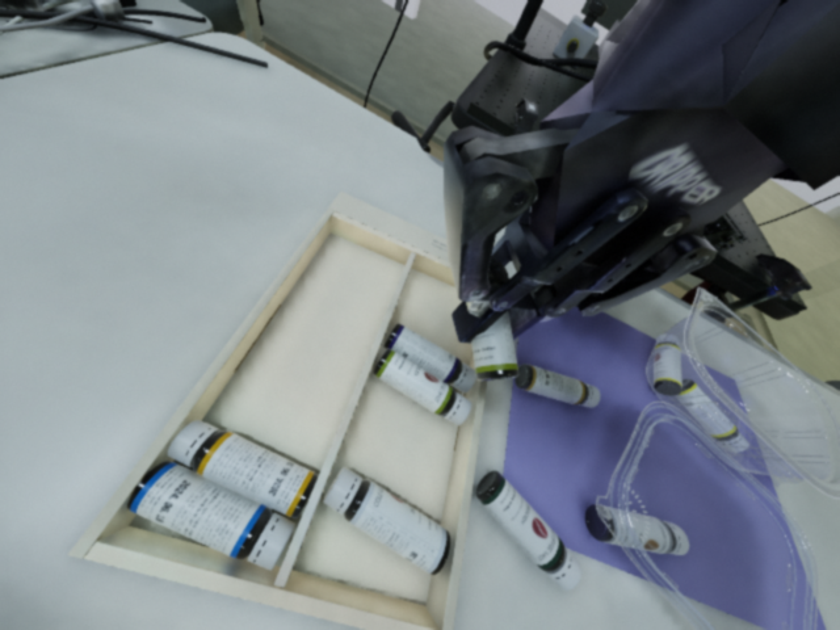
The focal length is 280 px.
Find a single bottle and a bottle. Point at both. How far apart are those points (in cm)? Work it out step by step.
Single bottle: pixel (387, 523), depth ≈ 16.3 cm
Bottle: pixel (492, 352), depth ≈ 15.3 cm
Gap across the image ≈ 11.5 cm
Depth gap = 16.3 − 15.3 = 1.0 cm
Straight-line distance = √(gap across the image² + depth gap²) = √(11.5² + 1.0²) = 11.5 cm
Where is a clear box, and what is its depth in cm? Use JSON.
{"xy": [743, 557], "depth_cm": 21.9}
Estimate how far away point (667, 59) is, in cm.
6.5
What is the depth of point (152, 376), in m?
0.18
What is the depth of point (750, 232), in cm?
56.8
